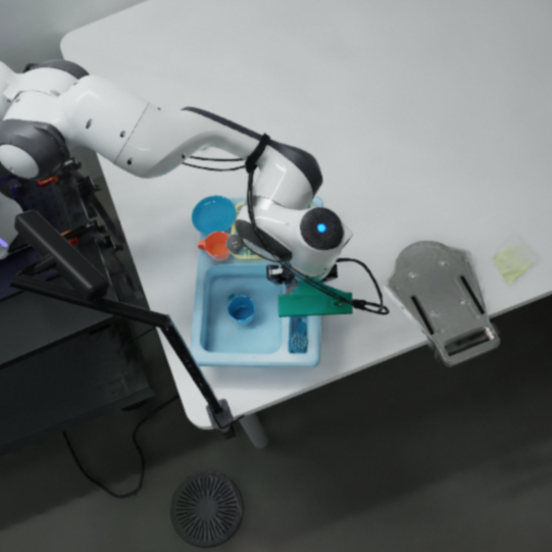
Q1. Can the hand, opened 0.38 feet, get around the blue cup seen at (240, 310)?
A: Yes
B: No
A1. A: Yes

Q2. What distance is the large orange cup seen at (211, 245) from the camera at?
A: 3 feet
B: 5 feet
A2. B: 5 feet

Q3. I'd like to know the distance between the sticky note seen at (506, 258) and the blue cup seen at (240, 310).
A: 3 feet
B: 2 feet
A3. B: 2 feet

